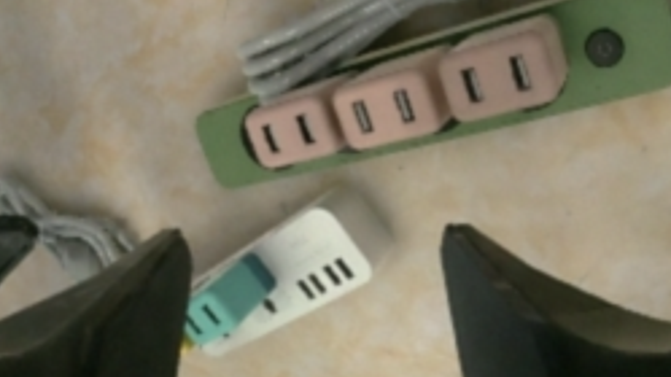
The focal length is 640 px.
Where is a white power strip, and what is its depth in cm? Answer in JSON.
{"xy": [335, 224], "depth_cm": 32.6}
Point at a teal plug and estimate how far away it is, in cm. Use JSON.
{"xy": [208, 311], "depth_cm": 32.5}
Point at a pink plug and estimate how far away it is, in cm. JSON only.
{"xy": [303, 127], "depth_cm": 26.2}
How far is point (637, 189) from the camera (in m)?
0.285
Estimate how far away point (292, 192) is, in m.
0.371
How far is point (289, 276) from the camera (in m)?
0.351
